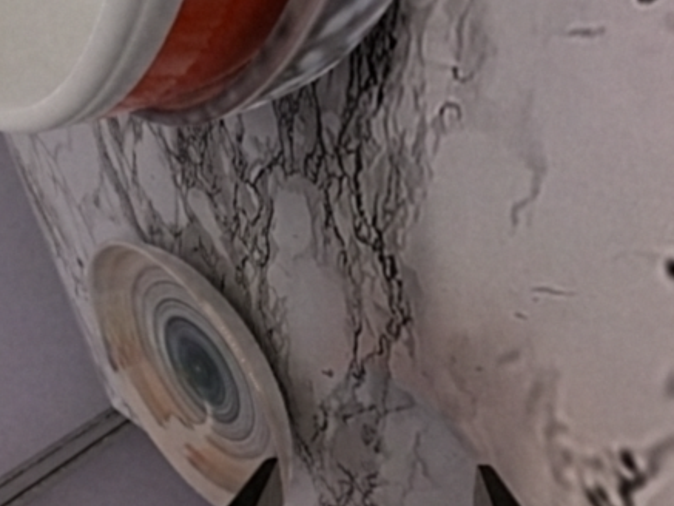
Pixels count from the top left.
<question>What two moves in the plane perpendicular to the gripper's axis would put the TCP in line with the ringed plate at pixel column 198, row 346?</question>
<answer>The in-plane displacement from the gripper axis to the ringed plate at pixel column 198, row 346 amounts to 11.5 centimeters left and 6.3 centimeters down.</answer>
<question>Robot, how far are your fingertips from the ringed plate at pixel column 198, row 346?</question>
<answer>Straight-line range from the fingertips to the ringed plate: 18.2 centimeters.</answer>
